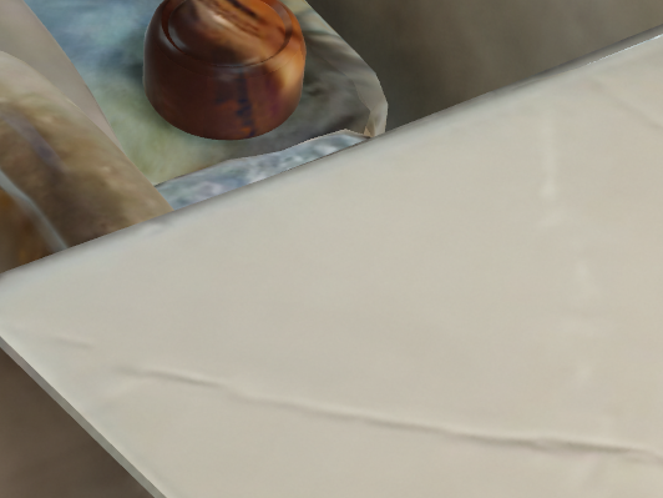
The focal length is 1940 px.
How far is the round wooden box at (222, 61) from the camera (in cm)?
80.2
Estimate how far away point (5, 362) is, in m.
0.497
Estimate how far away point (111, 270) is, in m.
0.482
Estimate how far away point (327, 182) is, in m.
0.519
